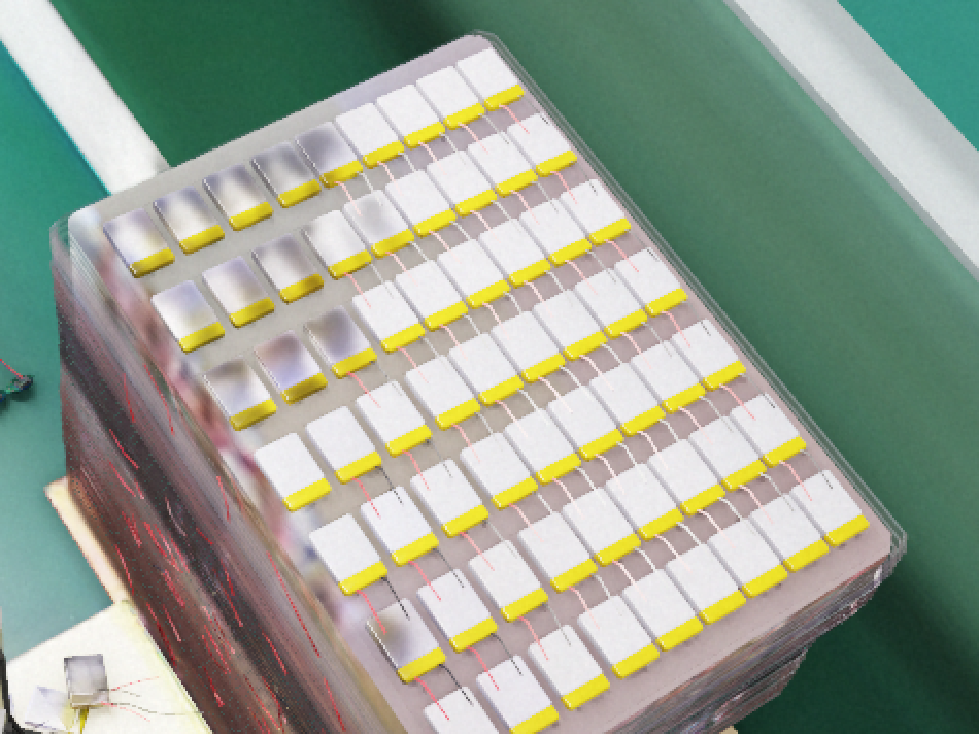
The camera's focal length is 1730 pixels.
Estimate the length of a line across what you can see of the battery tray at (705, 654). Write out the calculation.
Actual span ~ 30.5 cm
Edge pixels: (300, 107), (678, 697)
Span in the image = sqrt((678 - 300)**2 + (697 - 107)**2) = 701 px
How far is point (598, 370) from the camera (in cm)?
72.3
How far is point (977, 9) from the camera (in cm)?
118.6
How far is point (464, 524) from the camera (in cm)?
68.1
